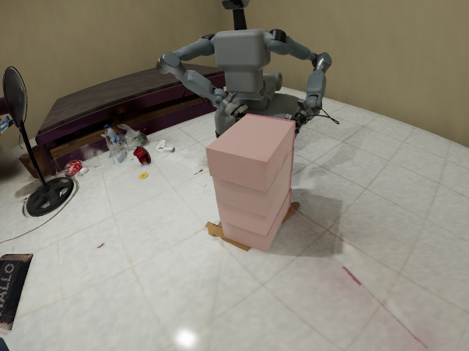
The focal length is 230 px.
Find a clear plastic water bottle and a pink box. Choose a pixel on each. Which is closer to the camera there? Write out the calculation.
Clear plastic water bottle: pixel (116, 156), depth ~ 149.0 cm
Pink box: pixel (234, 161), depth ~ 67.4 cm
Comparison: 67.4 < 149.0
Closer to the camera: pink box
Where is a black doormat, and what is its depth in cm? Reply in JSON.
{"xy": [22, 262], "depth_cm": 66.2}
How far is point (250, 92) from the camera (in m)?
1.30
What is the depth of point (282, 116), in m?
1.43
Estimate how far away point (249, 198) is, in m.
0.74
